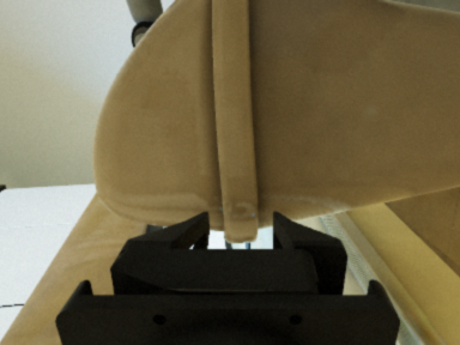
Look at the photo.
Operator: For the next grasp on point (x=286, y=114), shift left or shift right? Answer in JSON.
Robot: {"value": "right"}
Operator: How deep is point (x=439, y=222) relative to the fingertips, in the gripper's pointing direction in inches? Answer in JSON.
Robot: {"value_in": 6.9}
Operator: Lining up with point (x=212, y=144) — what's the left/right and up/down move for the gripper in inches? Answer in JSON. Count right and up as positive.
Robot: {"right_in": -0.7, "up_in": 1.6}
